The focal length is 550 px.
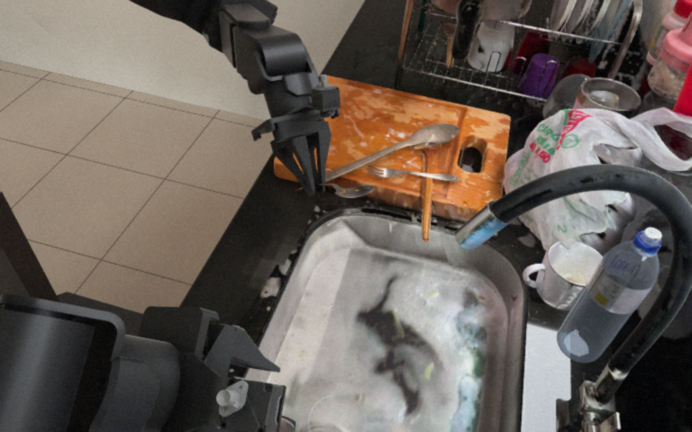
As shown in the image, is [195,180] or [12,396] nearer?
[12,396]

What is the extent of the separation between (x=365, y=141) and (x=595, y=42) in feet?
1.601

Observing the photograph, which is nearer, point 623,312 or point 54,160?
point 623,312

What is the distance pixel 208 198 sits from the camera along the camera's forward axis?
7.139ft

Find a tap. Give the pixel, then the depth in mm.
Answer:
(470,236), 467 mm

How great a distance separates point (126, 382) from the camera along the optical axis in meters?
0.293

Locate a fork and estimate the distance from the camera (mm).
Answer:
(387, 172), 918 mm

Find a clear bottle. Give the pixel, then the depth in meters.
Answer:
(587, 324), 0.673 meters

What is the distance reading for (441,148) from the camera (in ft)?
3.201

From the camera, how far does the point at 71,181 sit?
7.200 ft

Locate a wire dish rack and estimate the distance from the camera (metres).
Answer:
[405,36], 1.059 metres

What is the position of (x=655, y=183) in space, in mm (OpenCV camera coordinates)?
(236, -25, 420)

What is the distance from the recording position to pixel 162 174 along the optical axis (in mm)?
2258

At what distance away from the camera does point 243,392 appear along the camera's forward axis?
27.7 centimetres

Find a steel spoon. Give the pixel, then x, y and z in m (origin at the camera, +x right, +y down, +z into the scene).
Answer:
(341, 193), at (-0.006, -0.027, 0.654)

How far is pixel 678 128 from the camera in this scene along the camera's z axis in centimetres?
74.0

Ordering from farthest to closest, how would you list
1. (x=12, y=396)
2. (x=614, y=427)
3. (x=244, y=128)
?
(x=244, y=128) → (x=614, y=427) → (x=12, y=396)

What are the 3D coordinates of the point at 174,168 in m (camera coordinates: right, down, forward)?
(-0.712, -0.196, 2.285)

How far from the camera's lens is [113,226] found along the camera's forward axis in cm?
204.2

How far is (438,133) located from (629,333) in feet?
1.438

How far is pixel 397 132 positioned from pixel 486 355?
1.362ft

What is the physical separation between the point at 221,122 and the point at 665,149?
2.088 m
